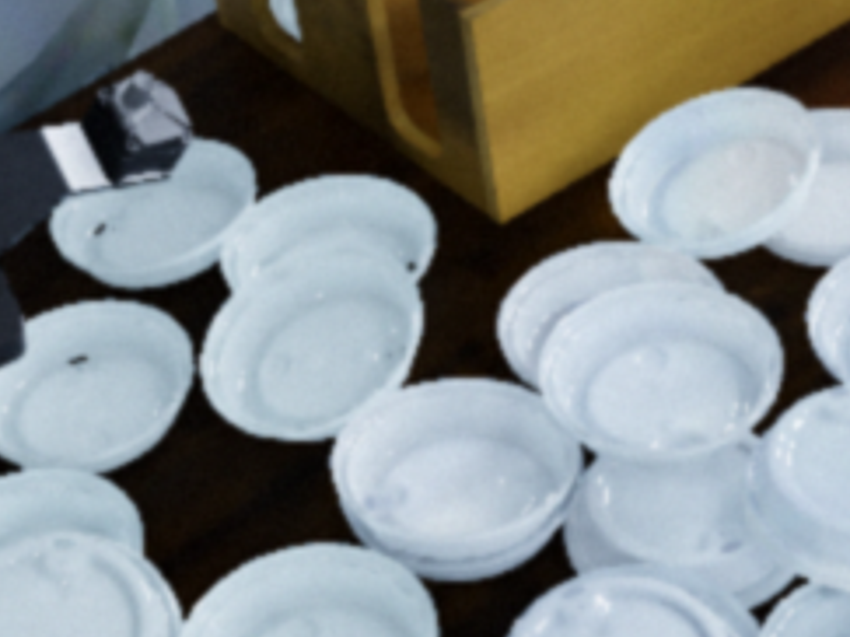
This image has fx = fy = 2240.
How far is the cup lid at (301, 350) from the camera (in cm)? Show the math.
Real size ≈ 9.1 cm
Opposite edges: (220, 411), (409, 270)
Size in pixels = √((409 − 220)² + (411 − 270)²) = 236 px
Distance = focal length × real size / size in pixels = 2240 × 9.1 / 236 = 86.4 cm
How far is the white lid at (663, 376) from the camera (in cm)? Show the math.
Real size ≈ 9.0 cm
Opposite edges: (538, 376), (780, 376)
Size in pixels = 780 − 538 = 242 px
Distance = focal length × real size / size in pixels = 2240 × 9.0 / 242 = 83.3 cm
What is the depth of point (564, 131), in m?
0.97
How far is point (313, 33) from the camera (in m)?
1.04
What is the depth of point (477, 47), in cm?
91.5
